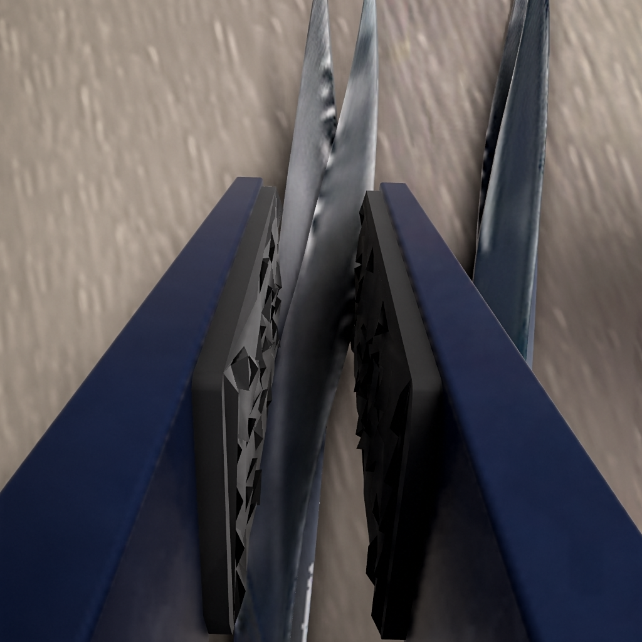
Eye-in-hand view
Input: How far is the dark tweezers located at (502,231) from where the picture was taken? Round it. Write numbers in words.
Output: ten centimetres
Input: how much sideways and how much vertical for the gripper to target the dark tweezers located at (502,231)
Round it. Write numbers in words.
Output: three centimetres right, then zero centimetres up
